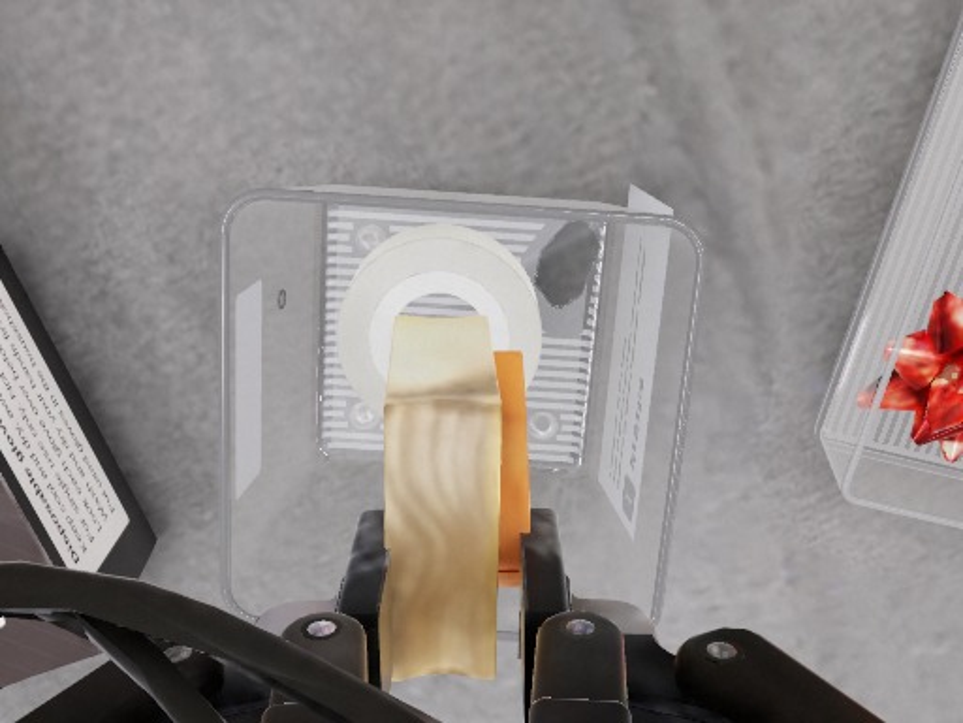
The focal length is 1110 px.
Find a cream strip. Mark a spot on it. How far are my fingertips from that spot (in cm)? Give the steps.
Where the fingertips would meet: pixel (458, 563), depth ≈ 20.0 cm
Cream strip: pixel (452, 411), depth ≈ 17.6 cm
Forward = object depth - fingertip depth = 17.6 - 20.0 = -2.4 cm
Right of the fingertips ≈ 0.0 cm
Down from the fingertips ≈ -2.8 cm
Distance = √(forward² + right² + down²) = √((-2.4)² + 0.0² + (-2.8)²) = 3.7 cm
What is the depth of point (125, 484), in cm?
32.4
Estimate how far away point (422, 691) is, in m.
0.348
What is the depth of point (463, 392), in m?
0.179
